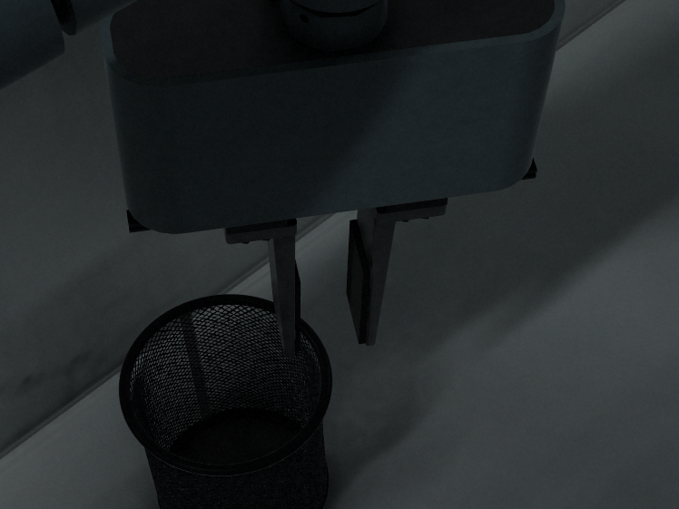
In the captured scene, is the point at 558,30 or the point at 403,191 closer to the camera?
the point at 558,30

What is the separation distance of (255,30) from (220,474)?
0.738 ft

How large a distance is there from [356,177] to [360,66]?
59 mm

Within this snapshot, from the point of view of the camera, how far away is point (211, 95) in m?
0.553

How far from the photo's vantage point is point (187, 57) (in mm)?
554

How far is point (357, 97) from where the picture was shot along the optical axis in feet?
1.865

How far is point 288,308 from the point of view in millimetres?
675

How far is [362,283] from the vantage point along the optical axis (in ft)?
2.209

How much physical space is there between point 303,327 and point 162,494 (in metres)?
0.106

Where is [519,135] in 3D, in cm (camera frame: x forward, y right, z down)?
(60.5, 6.5, -4.3)

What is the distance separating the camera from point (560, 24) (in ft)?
1.871

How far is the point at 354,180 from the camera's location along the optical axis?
0.605 meters

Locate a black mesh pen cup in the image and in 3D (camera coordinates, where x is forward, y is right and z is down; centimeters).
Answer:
(252, 452), at (82.3, -4.3, 9.8)

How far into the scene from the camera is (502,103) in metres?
0.586

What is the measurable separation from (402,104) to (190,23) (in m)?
0.078

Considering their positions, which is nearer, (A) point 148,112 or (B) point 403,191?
(A) point 148,112

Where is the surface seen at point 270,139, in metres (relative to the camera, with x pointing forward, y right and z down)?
(0.577, -0.024, -0.040)
